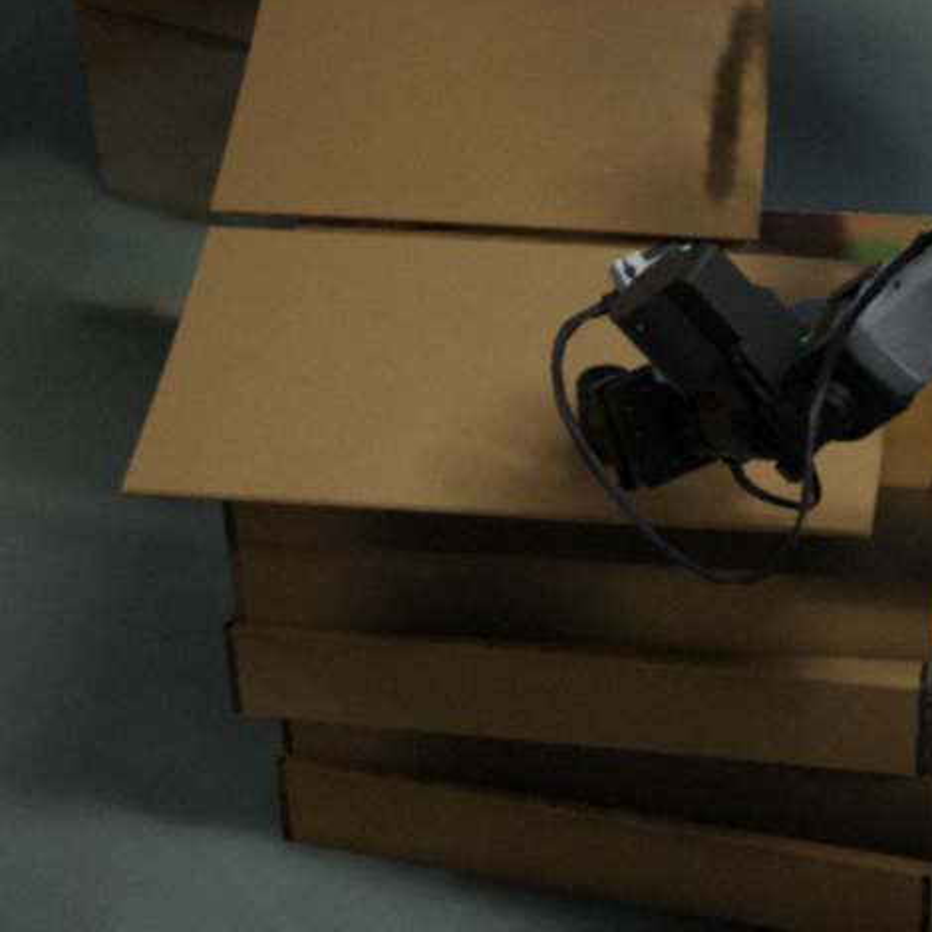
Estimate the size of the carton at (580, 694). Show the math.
Real span ≈ 47.2 cm
Edges: (228, 669), (927, 719)
Span in the image = sqrt((927 - 228)^2 + (719 - 669)^2) = 701 px
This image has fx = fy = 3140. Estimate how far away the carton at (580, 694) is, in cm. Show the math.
Distance from the camera = focal length * real span / span in the image = 3140 * 47.2 / 701 = 211.4 cm
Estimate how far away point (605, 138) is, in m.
2.244
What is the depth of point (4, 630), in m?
2.464
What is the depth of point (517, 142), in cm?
224.3
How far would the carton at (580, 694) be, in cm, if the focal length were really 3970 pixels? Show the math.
Distance from the camera = focal length * real span / span in the image = 3970 * 47.2 / 701 = 267.3 cm
